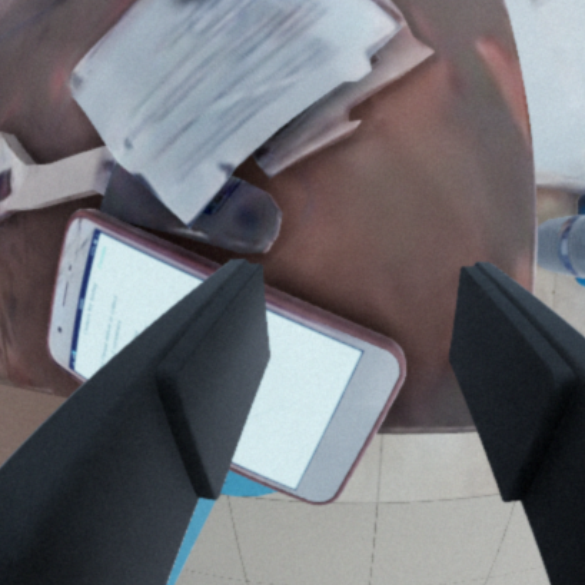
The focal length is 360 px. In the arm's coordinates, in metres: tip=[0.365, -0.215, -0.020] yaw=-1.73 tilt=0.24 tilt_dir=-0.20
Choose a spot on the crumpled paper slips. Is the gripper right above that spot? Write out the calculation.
Crumpled paper slips: pixel (261, 66)
Spot straight below the gripper: (356, 284)
Error right in the picture ≈ -0.035 m
Error up in the picture ≈ 0.083 m
Picture right, in the arm's axes = (cos(yaw), sin(yaw)) = (cos(-1.73), sin(-1.73)) = (-0.159, -0.987)
Picture up, in the arm's axes = (-sin(yaw), cos(yaw)) = (0.987, -0.159)
Move = error right · picture right + error up · picture up = -0.035 · (-0.159, -0.987) + 0.083 · (0.987, -0.159) = (0.087, 0.021) m
New position = tip + move = (0.365, -0.215) + (0.087, 0.021) = (0.452, -0.194) m
Length of the move = √(0.087² + 0.021²) = 0.089 m
Lined up (within 0.02 m)? 0.089 ≥ 0.02, so no
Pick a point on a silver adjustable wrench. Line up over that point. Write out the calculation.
Silver adjustable wrench: pixel (3, 195)
Spot straight below the gripper: (356, 284)
Error right in the picture ≈ -0.174 m
Error up in the picture ≈ 0.047 m
Picture right, in the arm's axes = (cos(yaw), sin(yaw)) = (cos(-1.73), sin(-1.73)) = (-0.159, -0.987)
Picture up, in the arm's axes = (-sin(yaw), cos(yaw)) = (0.987, -0.159)
Move = error right · picture right + error up · picture up = -0.174 · (-0.159, -0.987) + 0.047 · (0.987, -0.159) = (0.074, 0.164) m
New position = tip + move = (0.365, -0.215) + (0.074, 0.164) = (0.439, -0.051) m
Length of the move = √(0.074² + 0.164²) = 0.180 m
Lined up to begin with (within 0.02 m)? 0.180 ≥ 0.02, so no
